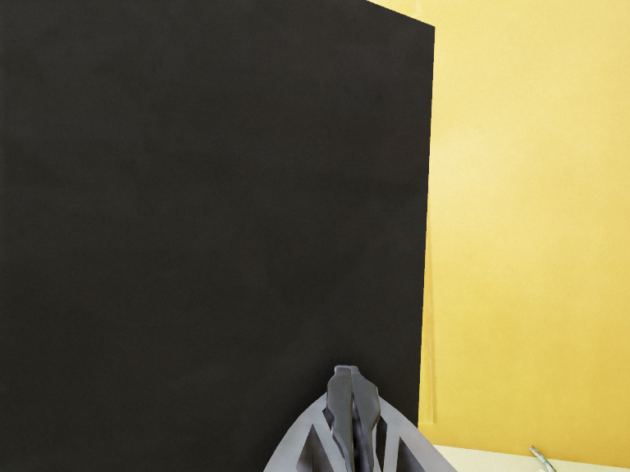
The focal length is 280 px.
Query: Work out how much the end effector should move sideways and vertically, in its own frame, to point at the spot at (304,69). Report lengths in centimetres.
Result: left by 1.1 centimetres, up by 9.8 centimetres
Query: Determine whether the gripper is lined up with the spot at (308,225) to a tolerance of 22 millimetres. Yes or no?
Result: no
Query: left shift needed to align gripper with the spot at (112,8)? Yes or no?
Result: yes
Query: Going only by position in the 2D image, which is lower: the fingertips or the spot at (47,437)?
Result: the spot at (47,437)
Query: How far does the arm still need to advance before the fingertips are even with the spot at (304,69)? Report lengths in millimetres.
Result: 25 millimetres
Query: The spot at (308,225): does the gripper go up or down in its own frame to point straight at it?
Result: up
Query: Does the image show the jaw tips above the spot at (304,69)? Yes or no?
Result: no
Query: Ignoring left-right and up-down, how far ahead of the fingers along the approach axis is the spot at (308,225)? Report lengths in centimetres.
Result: 1.3 centimetres
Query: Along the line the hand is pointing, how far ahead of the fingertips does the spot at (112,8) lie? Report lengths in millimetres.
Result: 7 millimetres
